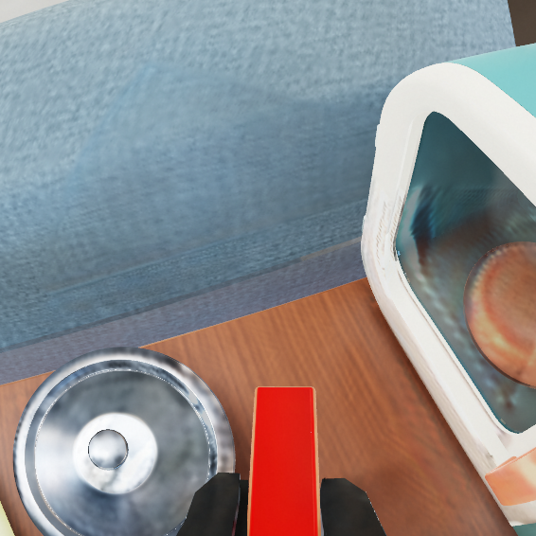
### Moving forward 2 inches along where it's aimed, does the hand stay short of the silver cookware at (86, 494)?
No

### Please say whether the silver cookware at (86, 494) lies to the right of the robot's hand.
No

